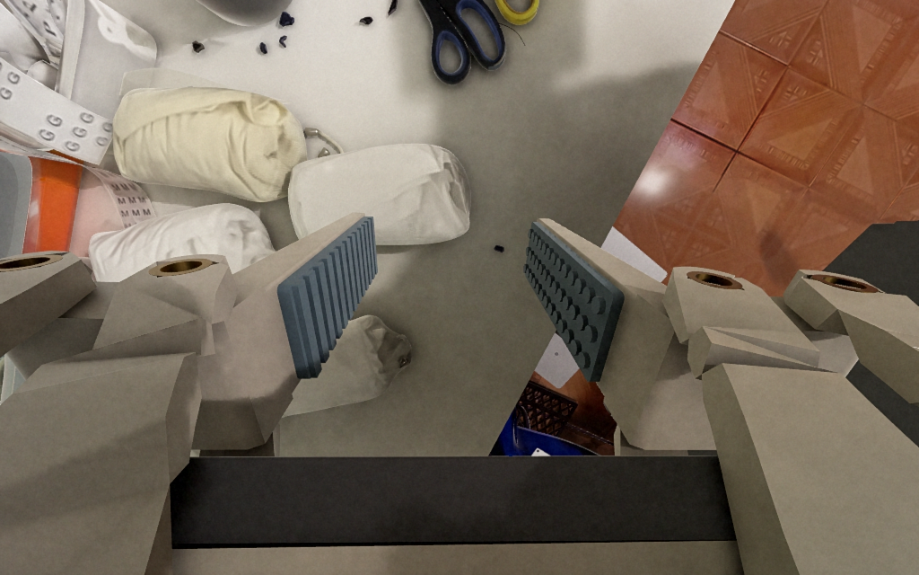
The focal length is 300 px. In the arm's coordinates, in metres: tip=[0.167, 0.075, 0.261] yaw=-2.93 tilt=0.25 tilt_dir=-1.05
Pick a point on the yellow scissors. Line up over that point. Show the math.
Yellow scissors: at (512, 13)
Going straight down, the gripper lands at: (465, 233)
Error right in the picture ≈ 0.040 m
Error up in the picture ≈ 0.215 m
Picture right, in the arm's axes = (cos(yaw), sin(yaw)) = (cos(-2.93), sin(-2.93)) = (-0.978, -0.210)
Picture up, in the arm's axes = (-sin(yaw), cos(yaw)) = (0.210, -0.978)
Move = error right × picture right + error up × picture up = 0.040 × (-0.978, -0.210) + 0.215 × (0.210, -0.978) = (0.006, -0.219) m
Goal = tip + move = (0.167, 0.075) + (0.006, -0.219) = (0.173, -0.144) m
Length of the move = √(0.006² + (-0.219)²) = 0.219 m
Lined up to begin with (within 0.02 m)? 0.219 ≥ 0.02, so no
